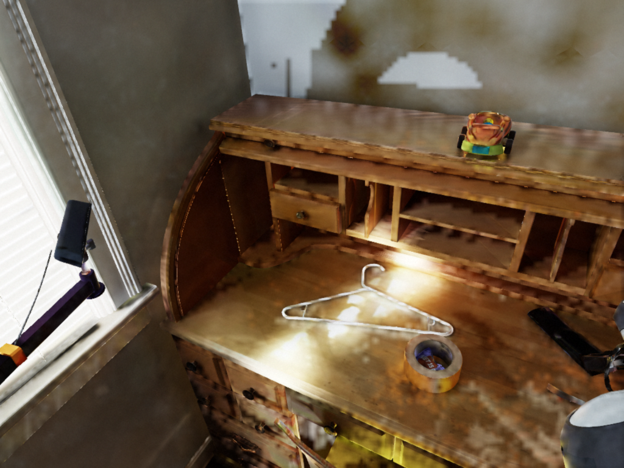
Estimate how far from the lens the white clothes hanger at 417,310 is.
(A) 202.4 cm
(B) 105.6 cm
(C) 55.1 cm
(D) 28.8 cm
B
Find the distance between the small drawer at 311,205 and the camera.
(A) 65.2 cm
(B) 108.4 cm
B
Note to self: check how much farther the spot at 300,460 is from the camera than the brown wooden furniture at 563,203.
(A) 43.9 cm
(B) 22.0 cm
A
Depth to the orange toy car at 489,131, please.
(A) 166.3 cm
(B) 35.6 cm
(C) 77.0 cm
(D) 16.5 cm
C
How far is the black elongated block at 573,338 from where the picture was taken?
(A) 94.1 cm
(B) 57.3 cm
A
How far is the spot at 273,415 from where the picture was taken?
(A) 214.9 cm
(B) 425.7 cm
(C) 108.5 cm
C
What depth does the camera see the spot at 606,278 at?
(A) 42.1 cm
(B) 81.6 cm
B
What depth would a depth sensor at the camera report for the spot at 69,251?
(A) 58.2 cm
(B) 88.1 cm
A
